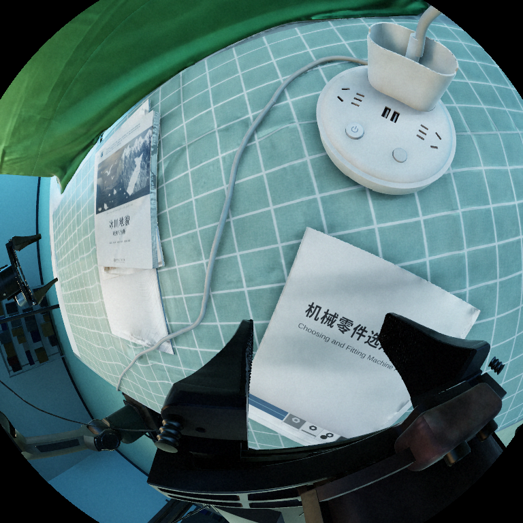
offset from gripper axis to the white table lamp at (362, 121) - 4.8cm right / 14.8cm up
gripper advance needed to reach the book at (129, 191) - 19.4cm
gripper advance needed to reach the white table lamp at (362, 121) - 5.7cm
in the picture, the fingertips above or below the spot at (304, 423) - above
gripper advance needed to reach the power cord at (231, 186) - 13.0cm
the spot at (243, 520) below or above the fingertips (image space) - below
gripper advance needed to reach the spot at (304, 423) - 3.7cm
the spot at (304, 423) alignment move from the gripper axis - 1.7cm right / 17.6cm down
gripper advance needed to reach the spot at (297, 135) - 11.1cm
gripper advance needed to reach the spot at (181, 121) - 18.4cm
